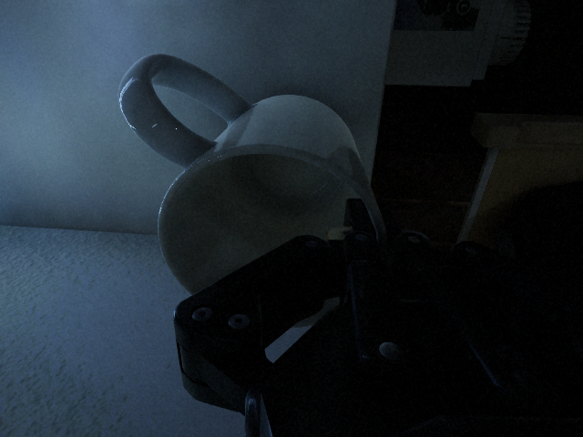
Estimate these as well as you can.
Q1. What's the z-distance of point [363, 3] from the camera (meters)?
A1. Approximately 0.189 m.

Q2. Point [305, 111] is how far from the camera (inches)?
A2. It's about 6.5 in away.

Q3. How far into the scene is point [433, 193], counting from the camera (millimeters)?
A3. About 758 mm.

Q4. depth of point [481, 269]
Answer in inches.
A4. About 4.5 in from the camera.

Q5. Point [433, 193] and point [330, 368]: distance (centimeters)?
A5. Approximately 74.6 cm.

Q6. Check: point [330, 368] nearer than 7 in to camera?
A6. Yes.

